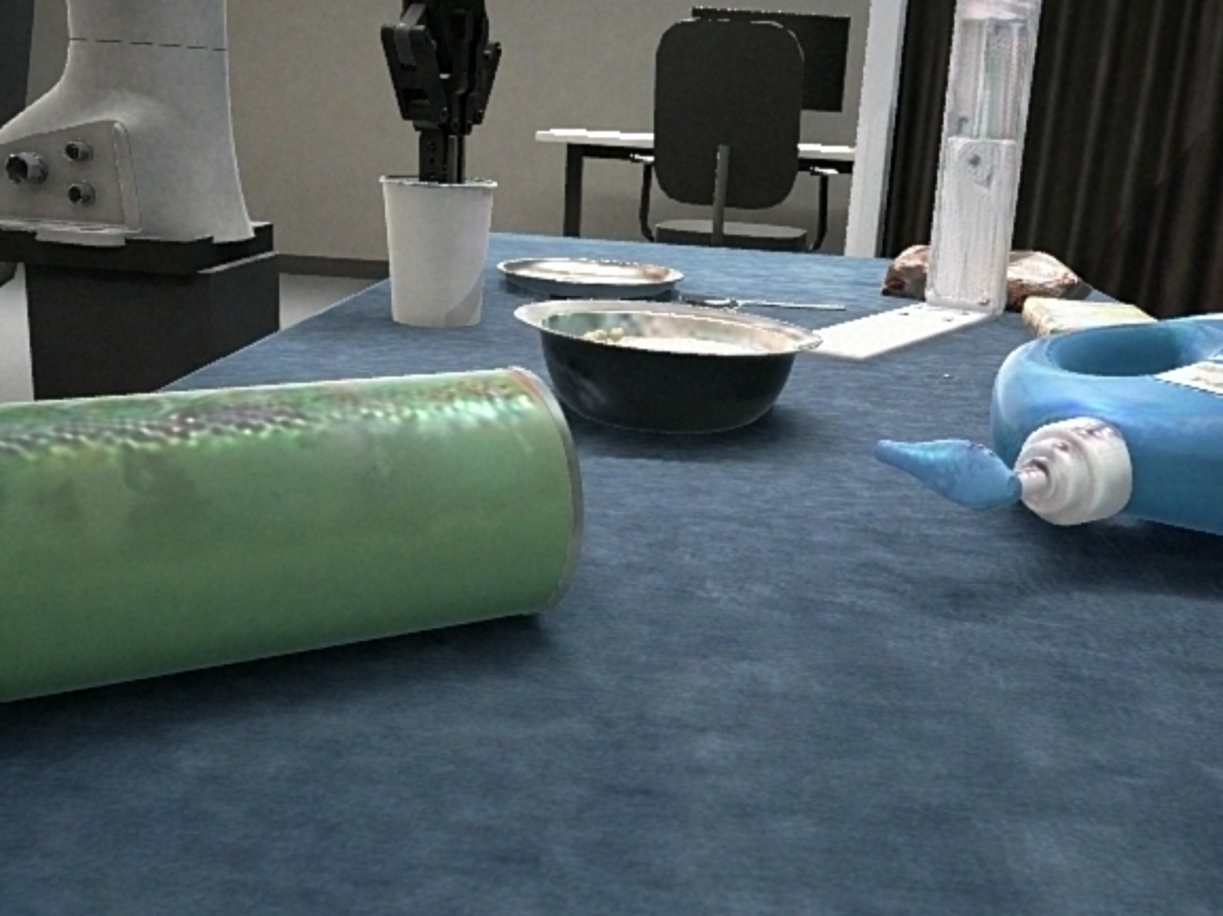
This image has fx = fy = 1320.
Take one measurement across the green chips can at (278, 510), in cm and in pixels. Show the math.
Physical span: about 6.3 cm
Edges: (270, 385), (288, 653)
Apparent span = sqrt((288 - 270)^2 + (653 - 385)^2) = 269 px
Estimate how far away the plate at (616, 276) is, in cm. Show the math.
Physical span: about 12.8 cm
Edges: (507, 278), (683, 278)
Apparent span = 683 - 507 = 176 px
Distance from the camera = focal length * physical span / apparent span = 1320 * 12.8 / 176 = 96.0 cm
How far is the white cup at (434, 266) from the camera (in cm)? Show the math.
Physical span: about 8.5 cm
Edges: (432, 327), (437, 184)
Apparent span = sqrt((437 - 432)^2 + (327 - 184)^2) = 143 px
Distance from the camera = focal length * physical span / apparent span = 1320 * 8.5 / 143 = 78.5 cm
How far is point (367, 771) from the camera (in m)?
0.272
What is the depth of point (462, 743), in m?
0.286
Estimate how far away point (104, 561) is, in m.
0.271
